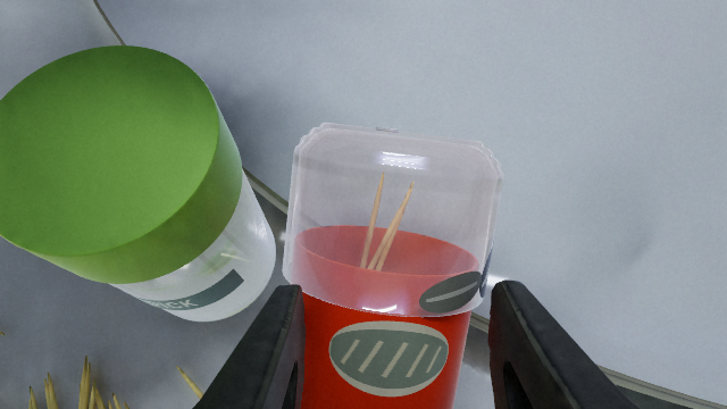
> How far back from the lens is the clear plastic container at (386, 186)? (in cm) Return JSON.
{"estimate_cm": 9.0}
> Depth estimate for the spot at (464, 394), please. (in cm) Return JSON.
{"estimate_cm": 15.4}
> need distance the clear plastic container at (386, 186) to the spot at (325, 119)
(in cm) Return JSON.
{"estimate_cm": 7.9}
> Estimate the distance from the camera to the spot at (700, 51). (in cm) Return JSON.
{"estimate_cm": 17.5}
> Quick one: depth of the spot at (211, 339)? (in cm) Return JSON.
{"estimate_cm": 16.1}
> Which sits in front relative to the camera, the spot at (325, 119) or the spot at (600, 345)? Return JSON.
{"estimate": "spot at (600, 345)"}
> I want to know how far the spot at (592, 245) is from the camera. (in cm) Return JSON.
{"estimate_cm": 14.5}
> How much distance separates the camera from the spot at (43, 334)? (in cm) Return JSON.
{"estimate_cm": 16.2}
